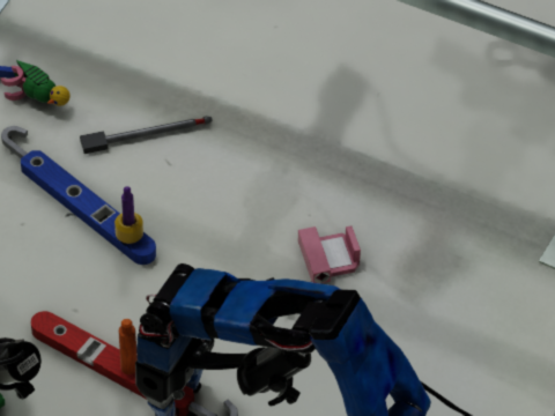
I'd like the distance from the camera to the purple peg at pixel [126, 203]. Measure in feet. 7.3
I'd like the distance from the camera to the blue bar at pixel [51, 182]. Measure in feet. 7.5
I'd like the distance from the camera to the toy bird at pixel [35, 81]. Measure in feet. 7.7
